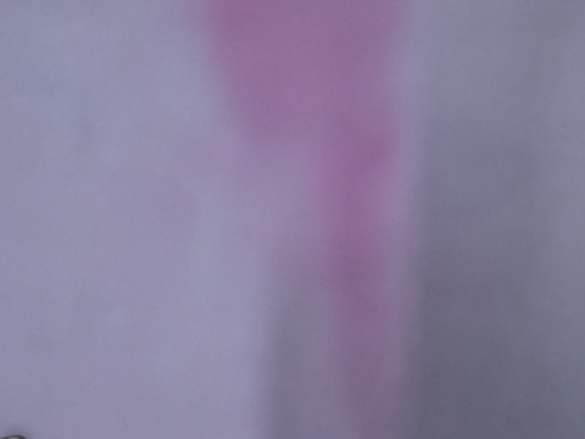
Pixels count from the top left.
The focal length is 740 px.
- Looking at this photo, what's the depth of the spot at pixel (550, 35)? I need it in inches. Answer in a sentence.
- The distance between the lens and the spot at pixel (550, 35) is 13.5 in.
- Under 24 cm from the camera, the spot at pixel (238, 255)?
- Nope.
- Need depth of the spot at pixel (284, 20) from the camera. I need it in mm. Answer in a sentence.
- From the viewpoint of this photo, the spot at pixel (284, 20) is 346 mm away.
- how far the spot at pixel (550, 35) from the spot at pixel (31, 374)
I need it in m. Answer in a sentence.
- A string stretched from the spot at pixel (550, 35) to the spot at pixel (31, 374) would measure 0.296 m.
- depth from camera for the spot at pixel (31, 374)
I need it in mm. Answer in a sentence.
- The spot at pixel (31, 374) is at a depth of 365 mm.
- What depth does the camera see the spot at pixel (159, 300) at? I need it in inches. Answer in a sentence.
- The spot at pixel (159, 300) appears at a camera distance of 14.1 in.
